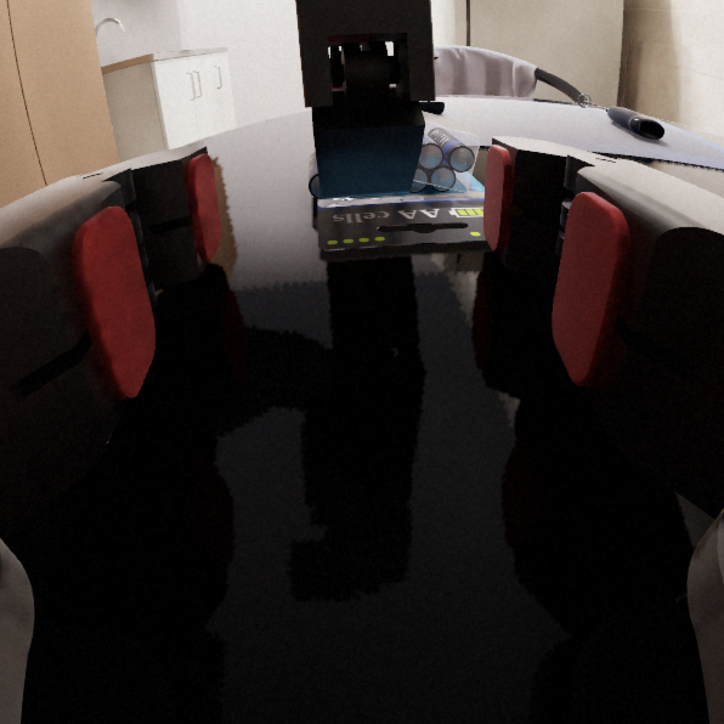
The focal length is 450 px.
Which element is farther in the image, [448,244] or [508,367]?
[448,244]

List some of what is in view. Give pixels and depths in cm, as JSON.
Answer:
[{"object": "black tapered utensil", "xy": [634, 125], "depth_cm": 35.8}]

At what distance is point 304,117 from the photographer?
0.424m

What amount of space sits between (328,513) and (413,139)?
4.83 inches

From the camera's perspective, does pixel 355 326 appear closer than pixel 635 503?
No

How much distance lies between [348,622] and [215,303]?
108 mm

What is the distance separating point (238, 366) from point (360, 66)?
0.323 feet

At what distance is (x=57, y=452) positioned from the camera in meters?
0.061

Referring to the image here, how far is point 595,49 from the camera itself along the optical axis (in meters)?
1.117

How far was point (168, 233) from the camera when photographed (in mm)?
120

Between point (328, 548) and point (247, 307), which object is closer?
point (328, 548)

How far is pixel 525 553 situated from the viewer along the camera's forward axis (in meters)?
0.073

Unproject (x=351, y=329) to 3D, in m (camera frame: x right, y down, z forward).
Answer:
(-0.003, -0.009, 0.127)

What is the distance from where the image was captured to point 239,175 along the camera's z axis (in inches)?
10.14

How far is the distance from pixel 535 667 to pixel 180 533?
6.8cm

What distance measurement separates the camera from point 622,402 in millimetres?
66

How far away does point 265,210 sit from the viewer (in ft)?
0.669

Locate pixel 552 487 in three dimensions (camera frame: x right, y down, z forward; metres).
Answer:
(0.038, 0.026, 0.083)
